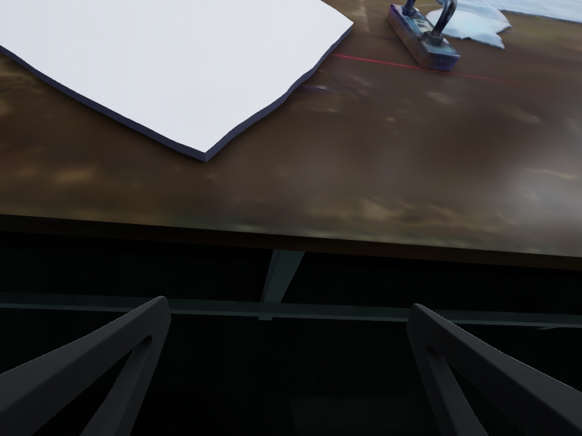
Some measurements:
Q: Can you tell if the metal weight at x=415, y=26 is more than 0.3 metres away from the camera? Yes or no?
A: yes
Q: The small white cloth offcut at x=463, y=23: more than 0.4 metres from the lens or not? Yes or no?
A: yes
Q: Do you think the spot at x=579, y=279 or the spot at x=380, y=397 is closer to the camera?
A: the spot at x=380, y=397
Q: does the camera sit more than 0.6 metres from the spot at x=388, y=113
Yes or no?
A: no
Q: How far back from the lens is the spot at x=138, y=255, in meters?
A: 1.000 metres
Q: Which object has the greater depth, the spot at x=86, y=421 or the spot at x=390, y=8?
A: the spot at x=86, y=421
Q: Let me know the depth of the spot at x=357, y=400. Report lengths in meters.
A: 0.879 metres
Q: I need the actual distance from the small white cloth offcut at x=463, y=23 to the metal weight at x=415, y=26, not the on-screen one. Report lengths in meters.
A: 0.191 metres
